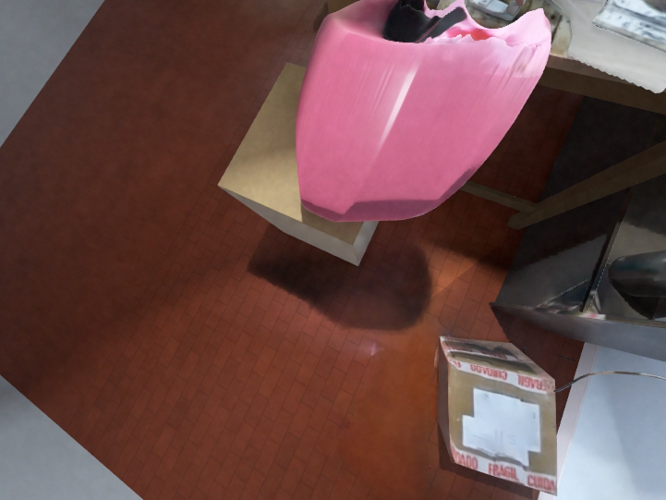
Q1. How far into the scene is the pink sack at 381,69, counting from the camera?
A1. Looks like 32.6 cm.

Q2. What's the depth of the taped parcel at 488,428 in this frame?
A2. 81.9 cm or so.

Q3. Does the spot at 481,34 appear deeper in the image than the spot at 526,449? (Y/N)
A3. N

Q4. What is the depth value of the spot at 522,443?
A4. About 79.3 cm.

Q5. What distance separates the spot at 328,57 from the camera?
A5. That's 37.9 cm.

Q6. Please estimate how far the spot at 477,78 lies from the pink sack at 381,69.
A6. About 13.4 cm, straight-line.

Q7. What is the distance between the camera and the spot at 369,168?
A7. Estimated at 40.0 cm.

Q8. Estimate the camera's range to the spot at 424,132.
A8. It's roughly 34.9 cm from the lens.

